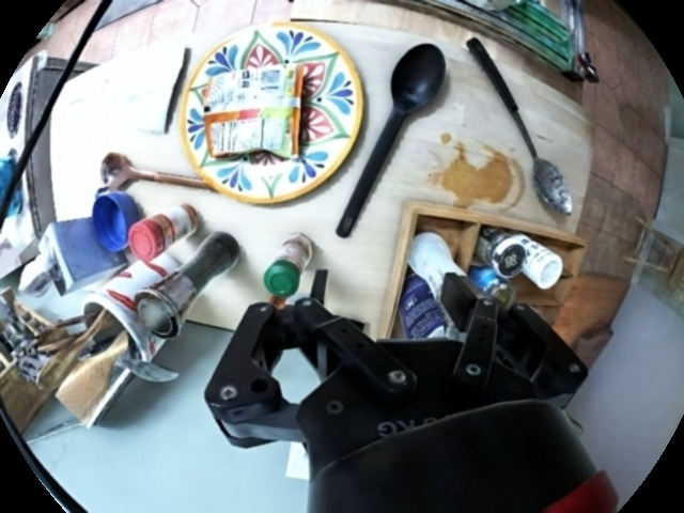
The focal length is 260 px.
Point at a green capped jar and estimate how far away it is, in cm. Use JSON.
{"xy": [298, 245], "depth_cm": 34.1}
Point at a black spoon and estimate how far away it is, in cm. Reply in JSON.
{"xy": [409, 73], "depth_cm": 28.0}
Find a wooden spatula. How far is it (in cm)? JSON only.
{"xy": [97, 384], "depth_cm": 21.7}
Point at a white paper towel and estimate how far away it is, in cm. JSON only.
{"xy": [145, 89], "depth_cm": 27.3}
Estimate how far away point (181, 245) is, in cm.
39.3
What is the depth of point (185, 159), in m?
0.336
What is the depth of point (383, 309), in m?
0.432
